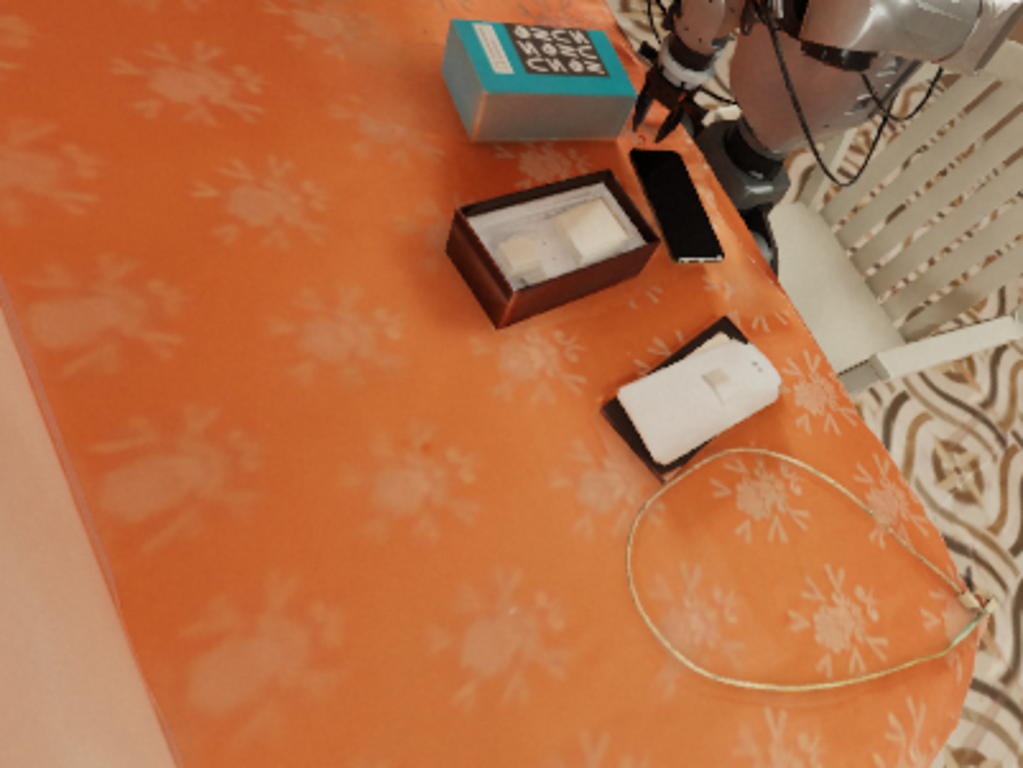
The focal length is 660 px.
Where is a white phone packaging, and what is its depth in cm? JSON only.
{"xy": [728, 396], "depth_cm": 66.0}
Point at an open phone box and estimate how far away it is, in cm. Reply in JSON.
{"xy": [483, 287], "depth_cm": 60.0}
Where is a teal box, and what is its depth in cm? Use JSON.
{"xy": [526, 88], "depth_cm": 66.9}
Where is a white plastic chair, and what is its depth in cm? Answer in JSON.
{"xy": [835, 327], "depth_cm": 130.0}
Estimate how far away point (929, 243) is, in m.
1.28
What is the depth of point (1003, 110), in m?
1.15
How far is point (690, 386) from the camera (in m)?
0.65
